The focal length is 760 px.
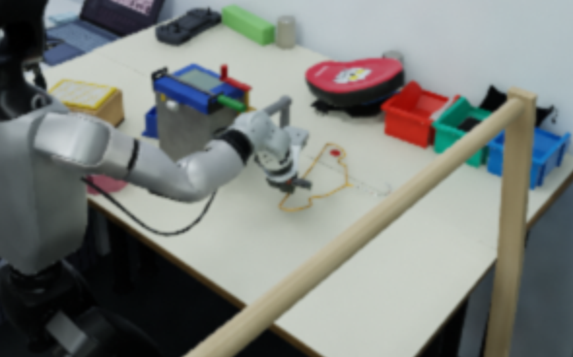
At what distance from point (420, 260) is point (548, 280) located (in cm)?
63.2

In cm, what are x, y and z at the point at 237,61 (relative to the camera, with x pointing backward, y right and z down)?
(-195.9, -12.6, -30.6)

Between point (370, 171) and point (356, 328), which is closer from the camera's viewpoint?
point (356, 328)

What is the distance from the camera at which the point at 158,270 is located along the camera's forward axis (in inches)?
94.72

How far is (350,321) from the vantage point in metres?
1.217

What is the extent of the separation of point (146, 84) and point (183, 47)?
0.222 metres

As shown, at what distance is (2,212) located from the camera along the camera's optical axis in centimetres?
117.3

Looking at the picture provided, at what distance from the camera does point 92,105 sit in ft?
5.200

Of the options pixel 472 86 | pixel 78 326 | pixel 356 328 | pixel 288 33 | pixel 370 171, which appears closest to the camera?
pixel 356 328

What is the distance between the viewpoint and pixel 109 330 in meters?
1.318

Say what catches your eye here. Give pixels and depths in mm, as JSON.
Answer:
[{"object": "red bin", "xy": [408, 121], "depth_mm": 1621}, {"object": "light green case", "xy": [234, 22], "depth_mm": 2093}, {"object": "dark grey handheld controller", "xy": [189, 28], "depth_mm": 2053}]

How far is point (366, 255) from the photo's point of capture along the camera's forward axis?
1346 millimetres

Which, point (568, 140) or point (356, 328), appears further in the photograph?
point (568, 140)

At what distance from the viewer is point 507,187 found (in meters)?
1.248

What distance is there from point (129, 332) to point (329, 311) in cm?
36.9

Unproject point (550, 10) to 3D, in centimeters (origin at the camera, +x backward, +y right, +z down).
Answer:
(-152.2, 53.9, -34.3)

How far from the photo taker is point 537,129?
1.644 meters

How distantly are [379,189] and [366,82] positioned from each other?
0.285 meters
